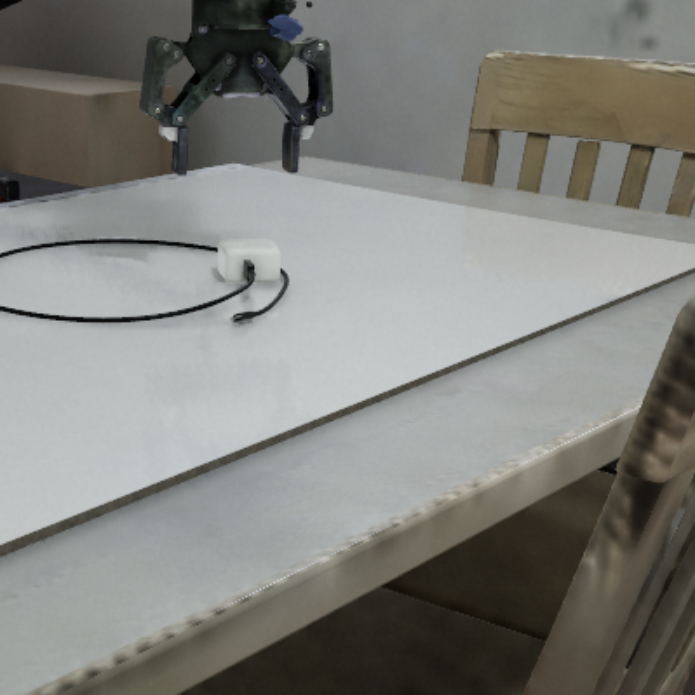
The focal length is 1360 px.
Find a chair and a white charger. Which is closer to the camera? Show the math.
Chair: pixel (566, 101), depth ≈ 160.0 cm
White charger: pixel (265, 256), depth ≈ 107.7 cm
Depths: 107.7 < 160.0
Answer: white charger
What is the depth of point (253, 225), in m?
1.294
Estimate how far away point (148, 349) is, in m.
0.914
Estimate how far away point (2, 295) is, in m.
1.037
